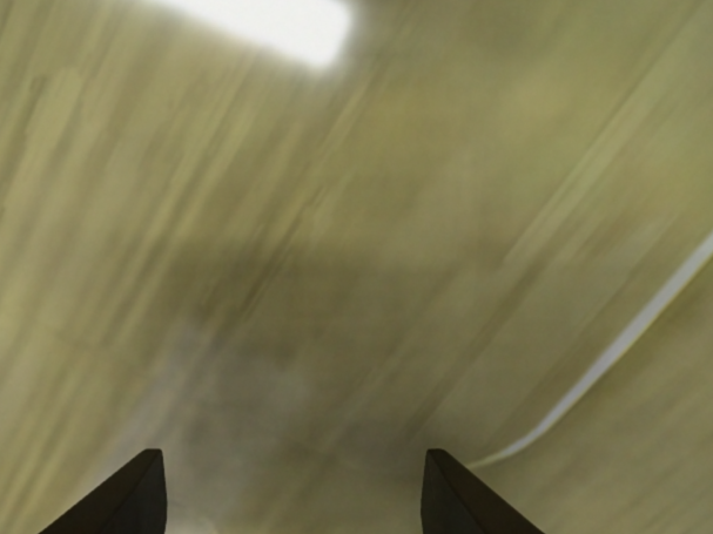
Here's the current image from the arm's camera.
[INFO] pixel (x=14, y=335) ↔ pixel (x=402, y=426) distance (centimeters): 8
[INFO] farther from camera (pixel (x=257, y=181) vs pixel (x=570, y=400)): pixel (x=570, y=400)
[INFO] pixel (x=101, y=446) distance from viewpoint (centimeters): 14
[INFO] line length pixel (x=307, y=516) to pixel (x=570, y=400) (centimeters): 6
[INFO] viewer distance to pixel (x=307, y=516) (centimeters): 15
